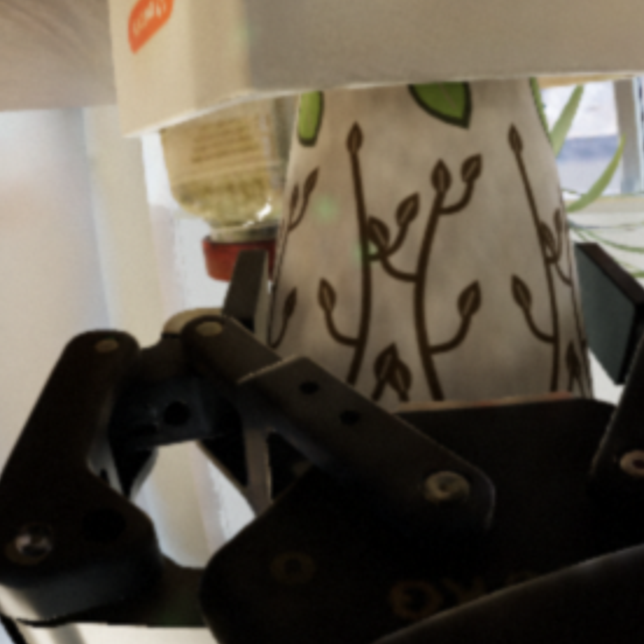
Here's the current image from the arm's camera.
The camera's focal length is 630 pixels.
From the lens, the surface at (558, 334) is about 12.3 cm away.
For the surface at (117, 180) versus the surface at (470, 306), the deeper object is the surface at (117, 180).
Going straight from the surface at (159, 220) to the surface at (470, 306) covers 171.1 cm.
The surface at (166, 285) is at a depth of 178.0 cm.
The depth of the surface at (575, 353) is 12.6 cm.
